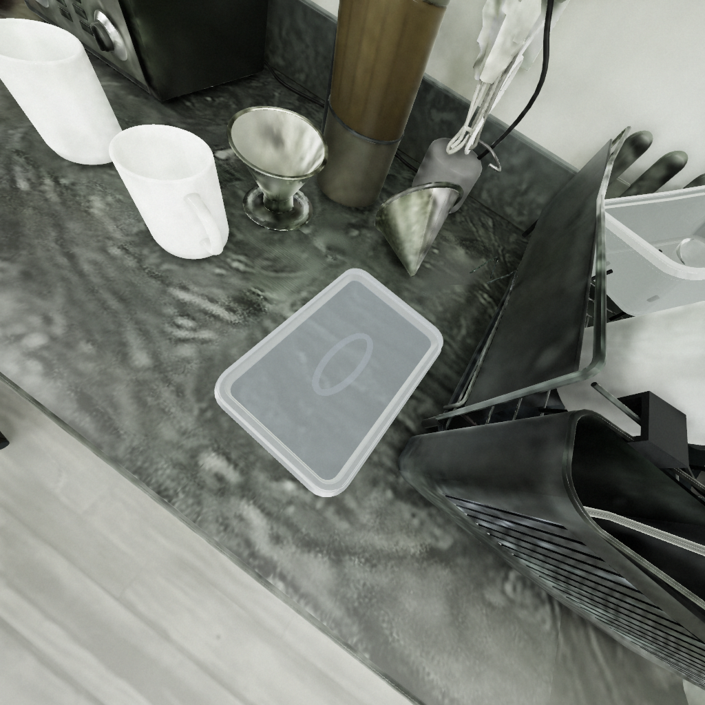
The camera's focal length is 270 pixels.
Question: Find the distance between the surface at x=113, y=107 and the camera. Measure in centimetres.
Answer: 36.1 cm.

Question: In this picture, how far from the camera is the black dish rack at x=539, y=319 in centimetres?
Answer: 20.2 cm.

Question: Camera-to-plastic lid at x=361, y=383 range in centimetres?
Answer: 27.7 cm.

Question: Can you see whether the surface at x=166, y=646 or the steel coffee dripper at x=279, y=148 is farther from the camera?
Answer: The surface at x=166, y=646.

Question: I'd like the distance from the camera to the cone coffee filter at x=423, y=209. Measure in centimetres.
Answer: 28.8 cm.

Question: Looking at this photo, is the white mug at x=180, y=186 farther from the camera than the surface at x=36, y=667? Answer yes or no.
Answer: No.

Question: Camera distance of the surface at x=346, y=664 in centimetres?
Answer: 82.9 cm.

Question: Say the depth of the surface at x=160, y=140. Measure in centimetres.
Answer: 24.7 cm.

